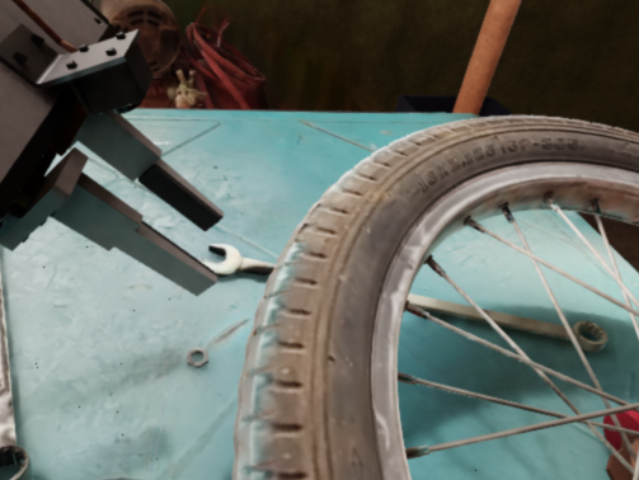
the wheel at (339, 316) distance from lens (cm):
18.7
range to pixel (191, 120) (cm):
48.3
pixel (34, 431) distance from viewpoint (cm):
23.1
